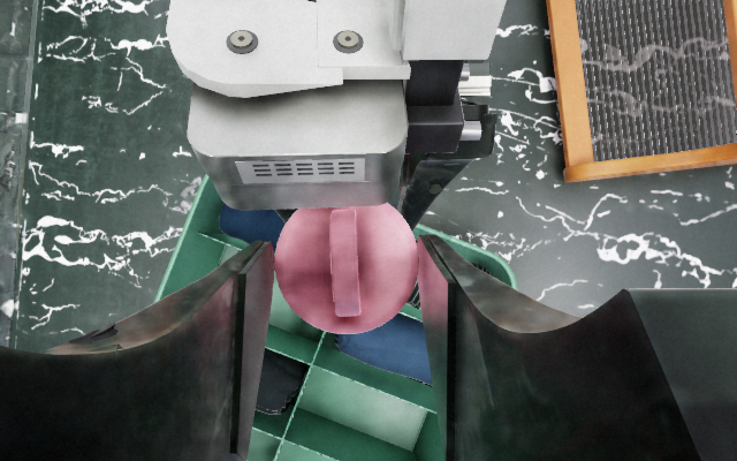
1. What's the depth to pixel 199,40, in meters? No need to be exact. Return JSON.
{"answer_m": 0.09}
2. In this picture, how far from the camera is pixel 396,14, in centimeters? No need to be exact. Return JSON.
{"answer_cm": 8}
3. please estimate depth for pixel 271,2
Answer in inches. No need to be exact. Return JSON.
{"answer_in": 4}
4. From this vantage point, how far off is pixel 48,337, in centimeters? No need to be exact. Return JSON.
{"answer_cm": 42}
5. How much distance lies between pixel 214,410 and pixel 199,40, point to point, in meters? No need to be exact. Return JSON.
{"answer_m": 0.08}
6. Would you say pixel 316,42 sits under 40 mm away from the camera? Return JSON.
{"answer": false}
